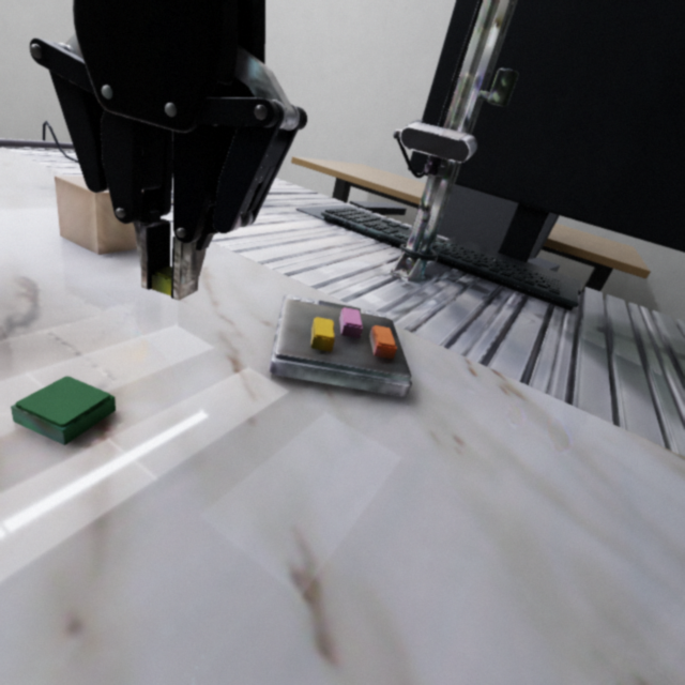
For the orange toy brick at pixel 387,346 and the green toy brick at pixel 73,404, whose distance to the camera is larger? The orange toy brick.
For this image, is the camera closer to the keyboard at pixel 549,287 or not, when compared with the pink toy brick at pixel 347,322? No.
Estimate depth: the surface at 641,469. About 29.4 centimetres.
Estimate the true distance between the surface at 641,469 and the orange toy brick at pixel 387,346. About 20.4 centimetres.
Can you tell how far the yellow toy brick at pixel 319,333 is from the camera? About 29.6 centimetres.
Who's farther from the camera here, the surface at 580,360 or the surface at 162,606? The surface at 580,360.
How far from the camera would you say the surface at 320,364 is? About 28.5 centimetres.
How far into the scene is the surface at 284,272, counting from the camera? About 47.8 centimetres.
